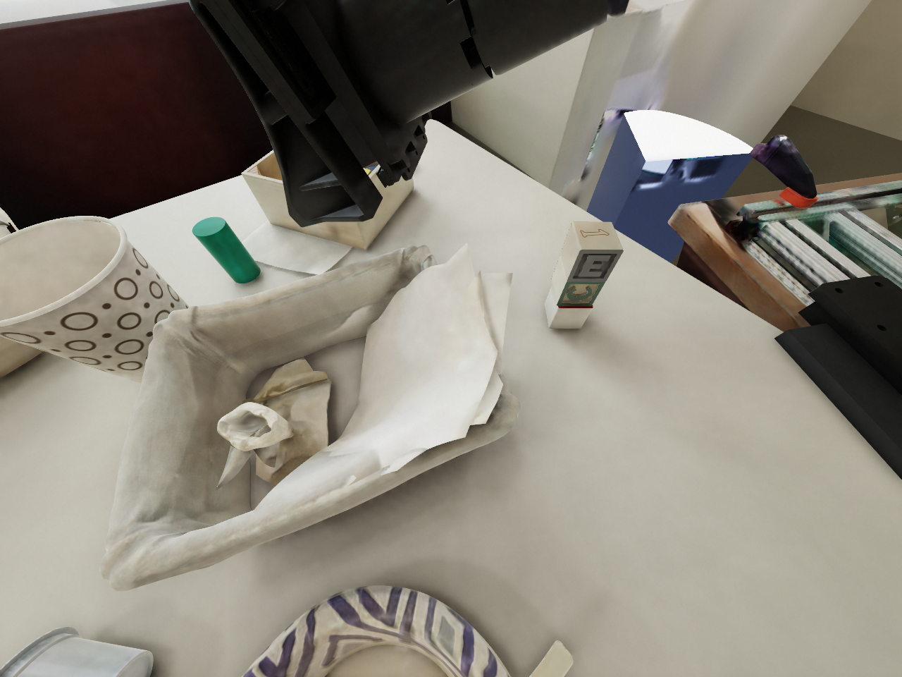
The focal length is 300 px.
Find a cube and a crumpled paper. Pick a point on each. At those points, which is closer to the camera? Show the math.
Cube: at (576, 295), depth ≈ 24.8 cm
Crumpled paper: at (262, 424), depth ≈ 17.8 cm
Comparison: 17.8 < 24.8
Closer to the camera: crumpled paper
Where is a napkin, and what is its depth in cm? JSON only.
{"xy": [310, 260], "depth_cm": 33.0}
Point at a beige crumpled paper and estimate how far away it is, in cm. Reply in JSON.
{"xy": [285, 382], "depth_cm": 21.7}
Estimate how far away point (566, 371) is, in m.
0.26
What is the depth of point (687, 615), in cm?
17.5
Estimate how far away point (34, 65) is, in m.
0.56
